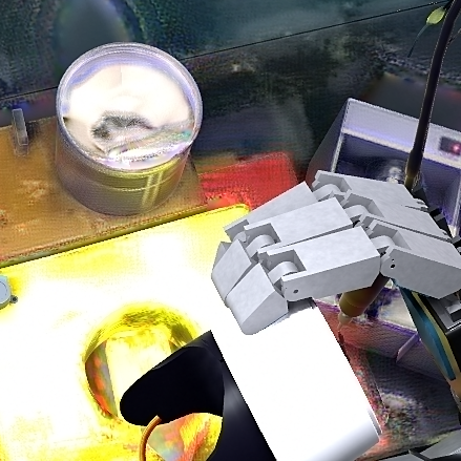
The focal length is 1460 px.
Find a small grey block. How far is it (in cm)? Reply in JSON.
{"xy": [20, 123], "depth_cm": 135.5}
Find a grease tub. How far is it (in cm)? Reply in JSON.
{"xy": [121, 122], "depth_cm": 132.1}
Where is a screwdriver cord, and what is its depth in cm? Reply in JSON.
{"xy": [417, 152], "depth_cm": 101.4}
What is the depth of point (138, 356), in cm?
134.8
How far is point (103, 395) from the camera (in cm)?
135.6
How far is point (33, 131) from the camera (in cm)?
137.8
